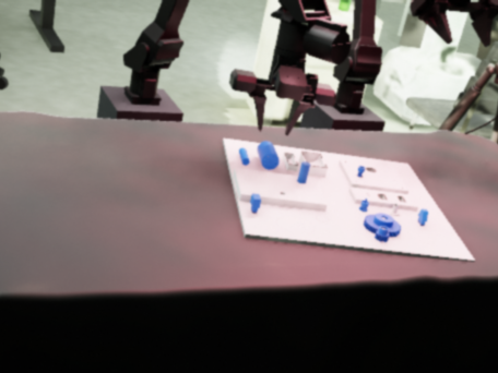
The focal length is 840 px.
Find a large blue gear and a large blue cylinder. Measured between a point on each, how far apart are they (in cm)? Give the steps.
Large blue gear: at (369, 221), depth ≈ 138.6 cm
Large blue cylinder: at (268, 158), depth ≈ 151.4 cm
Offset in the image plane ≈ 20.1 cm
Depth offset = 151.4 − 138.6 = 12.8 cm
Total distance = √(offset in the image plane² + depth offset²) = √(20.1² + 12.8²) = 23.8 cm
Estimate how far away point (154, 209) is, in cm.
130.7
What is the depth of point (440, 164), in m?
1.754
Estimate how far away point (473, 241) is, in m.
1.439
